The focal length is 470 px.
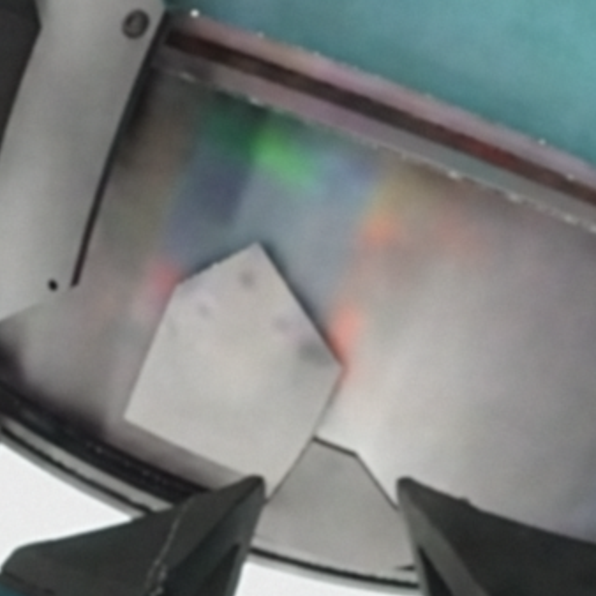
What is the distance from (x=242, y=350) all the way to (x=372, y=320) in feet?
0.159

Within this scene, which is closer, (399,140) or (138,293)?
(399,140)

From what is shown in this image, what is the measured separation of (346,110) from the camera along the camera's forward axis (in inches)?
5.16

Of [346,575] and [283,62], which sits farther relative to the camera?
[346,575]

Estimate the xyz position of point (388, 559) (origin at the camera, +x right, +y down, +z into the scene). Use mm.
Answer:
(27, 90, 142)

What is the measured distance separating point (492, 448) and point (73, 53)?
210 mm

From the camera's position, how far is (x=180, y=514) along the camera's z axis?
0.320ft

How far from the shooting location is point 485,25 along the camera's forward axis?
135mm

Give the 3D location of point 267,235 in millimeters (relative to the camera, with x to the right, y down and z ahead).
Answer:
(-11, -22, 166)

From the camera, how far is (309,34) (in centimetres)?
13.7

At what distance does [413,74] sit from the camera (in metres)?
0.137

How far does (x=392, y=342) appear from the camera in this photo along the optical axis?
17.3 centimetres

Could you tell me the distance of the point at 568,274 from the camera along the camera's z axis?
16.1 centimetres

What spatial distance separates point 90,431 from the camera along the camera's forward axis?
198mm

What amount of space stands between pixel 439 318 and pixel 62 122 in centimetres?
14.2

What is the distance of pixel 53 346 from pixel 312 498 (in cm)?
12.5

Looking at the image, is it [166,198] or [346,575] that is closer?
[166,198]
